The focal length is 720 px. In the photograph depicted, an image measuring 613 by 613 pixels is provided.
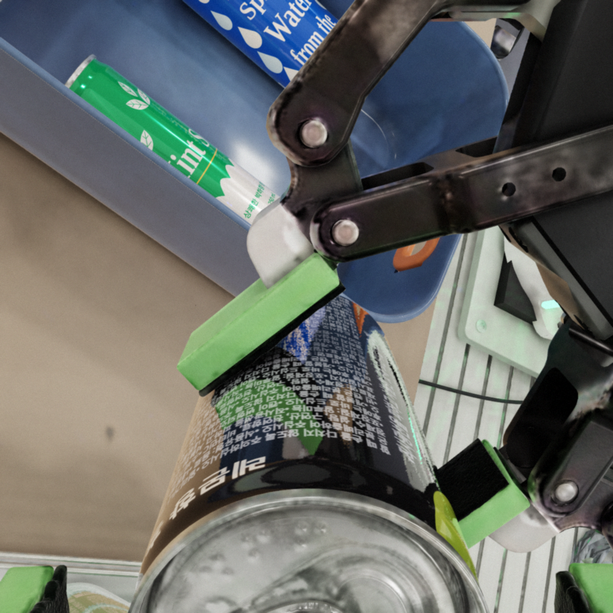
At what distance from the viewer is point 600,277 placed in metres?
0.14

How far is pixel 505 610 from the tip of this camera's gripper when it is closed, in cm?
61.8

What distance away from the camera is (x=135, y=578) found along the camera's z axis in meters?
0.36

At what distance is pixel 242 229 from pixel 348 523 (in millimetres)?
246

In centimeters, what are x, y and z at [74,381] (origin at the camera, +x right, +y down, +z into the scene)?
(-12.1, 3.9, 37.7)

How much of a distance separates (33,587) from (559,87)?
0.12m

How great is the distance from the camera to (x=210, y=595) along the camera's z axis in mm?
103

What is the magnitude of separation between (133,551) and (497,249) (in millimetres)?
484

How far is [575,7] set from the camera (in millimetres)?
127

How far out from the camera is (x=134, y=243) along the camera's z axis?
0.41 m

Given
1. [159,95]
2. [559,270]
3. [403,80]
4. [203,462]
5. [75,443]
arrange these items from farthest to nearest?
1. [403,80]
2. [159,95]
3. [75,443]
4. [559,270]
5. [203,462]

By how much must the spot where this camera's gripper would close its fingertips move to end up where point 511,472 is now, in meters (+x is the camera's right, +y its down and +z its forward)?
(0.044, -0.010, 0.036)

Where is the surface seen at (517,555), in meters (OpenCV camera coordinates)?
(0.200, 0.236, 0.684)

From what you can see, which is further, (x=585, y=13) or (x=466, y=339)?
(x=466, y=339)

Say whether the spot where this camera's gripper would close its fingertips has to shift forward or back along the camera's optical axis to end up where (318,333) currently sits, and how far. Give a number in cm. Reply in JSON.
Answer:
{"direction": "forward", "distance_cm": 4.0}

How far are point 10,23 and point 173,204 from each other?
148 mm

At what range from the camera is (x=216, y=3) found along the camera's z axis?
16.37 inches

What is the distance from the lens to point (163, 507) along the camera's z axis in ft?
0.38

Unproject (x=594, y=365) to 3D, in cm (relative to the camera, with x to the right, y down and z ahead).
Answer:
(5.9, 1.2, 14.8)

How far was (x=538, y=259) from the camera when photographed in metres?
0.14

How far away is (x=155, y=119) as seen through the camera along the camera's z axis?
1.195 ft

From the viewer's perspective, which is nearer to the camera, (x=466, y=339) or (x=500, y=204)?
(x=500, y=204)

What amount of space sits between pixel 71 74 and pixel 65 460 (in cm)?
21.0

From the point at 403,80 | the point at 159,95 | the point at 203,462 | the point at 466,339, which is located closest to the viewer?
the point at 203,462

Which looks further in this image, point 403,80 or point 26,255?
point 403,80

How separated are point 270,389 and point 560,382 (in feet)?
0.24

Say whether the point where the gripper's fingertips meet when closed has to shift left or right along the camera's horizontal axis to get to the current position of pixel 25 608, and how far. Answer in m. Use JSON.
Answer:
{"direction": "left", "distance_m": 0.039}
